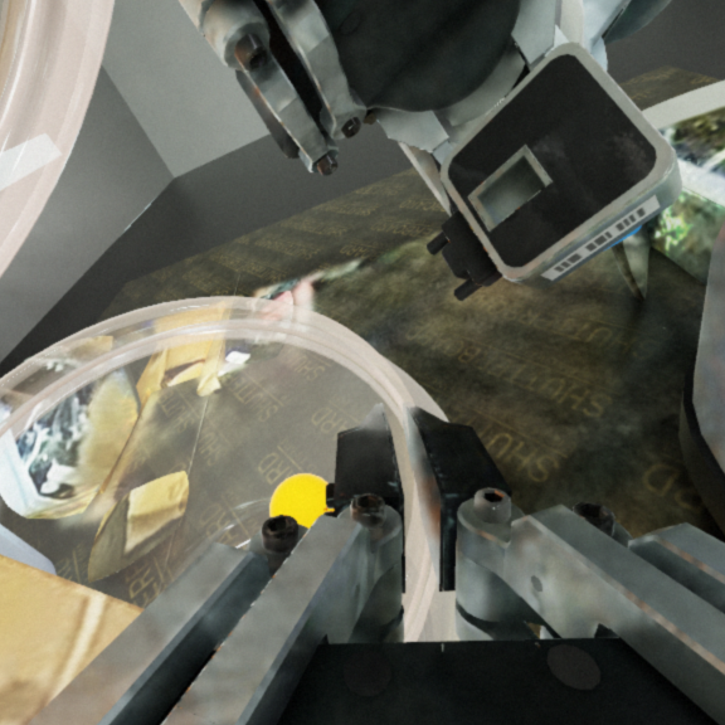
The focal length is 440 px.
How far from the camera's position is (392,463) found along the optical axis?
84 mm

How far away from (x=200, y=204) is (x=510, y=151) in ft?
6.295

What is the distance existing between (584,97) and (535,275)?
3.9 centimetres

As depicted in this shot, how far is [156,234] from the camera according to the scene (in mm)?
1708

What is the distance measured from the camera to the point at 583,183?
102mm

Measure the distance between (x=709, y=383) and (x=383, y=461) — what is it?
28.6 centimetres

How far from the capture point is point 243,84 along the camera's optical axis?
0.384 ft

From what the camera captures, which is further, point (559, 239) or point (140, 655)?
point (559, 239)

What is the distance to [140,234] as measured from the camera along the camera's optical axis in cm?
181.5

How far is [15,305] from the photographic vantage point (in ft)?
4.543

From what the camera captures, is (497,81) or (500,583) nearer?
(500,583)

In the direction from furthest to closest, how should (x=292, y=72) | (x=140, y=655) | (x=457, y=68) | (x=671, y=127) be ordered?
1. (x=671, y=127)
2. (x=457, y=68)
3. (x=292, y=72)
4. (x=140, y=655)

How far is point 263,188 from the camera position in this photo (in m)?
1.605

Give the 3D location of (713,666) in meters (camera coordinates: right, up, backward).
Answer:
(0.028, -0.025, -0.036)

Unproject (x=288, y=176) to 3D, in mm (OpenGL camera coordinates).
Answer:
(-267, 663, -1587)

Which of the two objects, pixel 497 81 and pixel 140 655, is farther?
pixel 497 81

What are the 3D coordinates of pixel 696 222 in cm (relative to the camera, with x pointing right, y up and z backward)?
(35.7, 14.9, -48.7)

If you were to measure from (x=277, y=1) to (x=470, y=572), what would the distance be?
0.095 meters

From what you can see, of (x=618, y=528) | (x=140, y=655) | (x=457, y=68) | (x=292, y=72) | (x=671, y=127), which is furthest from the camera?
(x=671, y=127)

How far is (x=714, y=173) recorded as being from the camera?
473 mm

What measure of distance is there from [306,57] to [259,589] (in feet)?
0.277

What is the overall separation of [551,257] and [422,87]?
6.0 centimetres

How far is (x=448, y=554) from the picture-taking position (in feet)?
0.254
